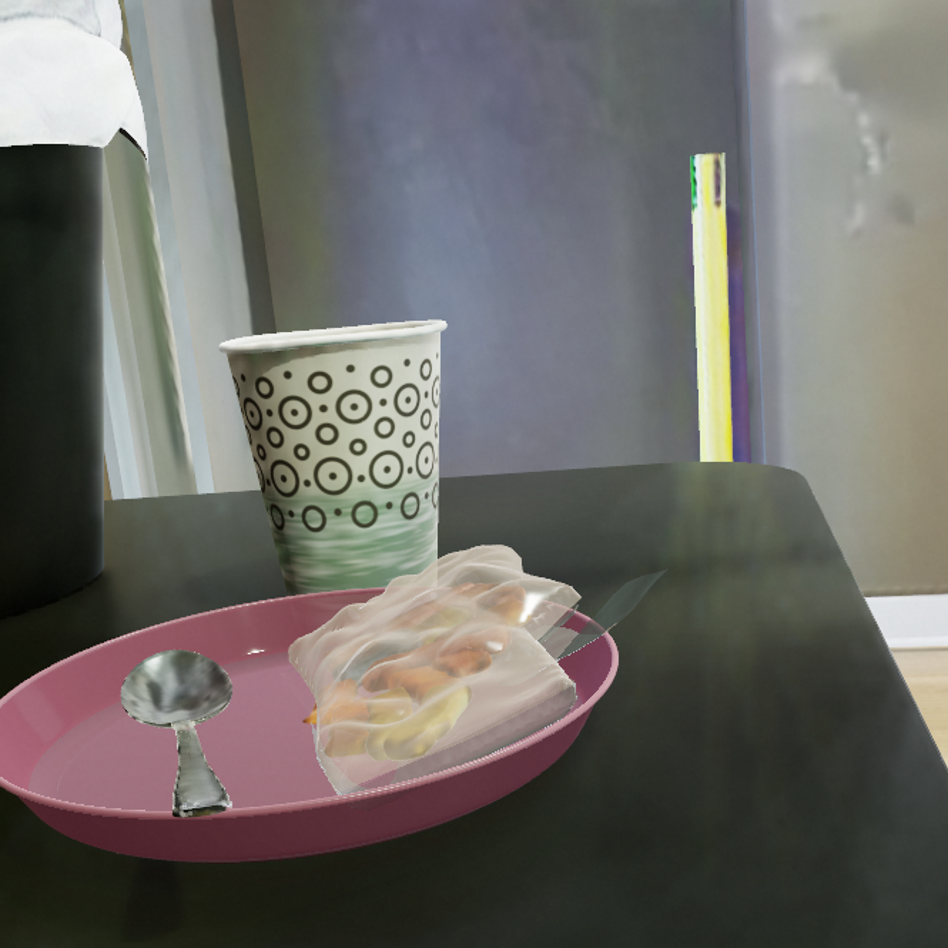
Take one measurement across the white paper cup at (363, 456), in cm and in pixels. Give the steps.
Real size ≈ 7.1 cm
Endpoints: (255, 467), (438, 449)
Apparent size = sqrt((438 - 255)^2 + (467 - 449)^2) = 184 px
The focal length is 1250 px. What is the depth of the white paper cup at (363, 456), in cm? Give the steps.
Distance = focal length * real size / apparent size = 1250 * 7.1 / 184 = 48.2 cm
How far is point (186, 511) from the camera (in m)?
0.78
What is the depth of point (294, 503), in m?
0.48
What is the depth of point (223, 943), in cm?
27.3
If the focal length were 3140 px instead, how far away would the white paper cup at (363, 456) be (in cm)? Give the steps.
Distance = focal length * real size / apparent size = 3140 * 7.1 / 184 = 121.2 cm
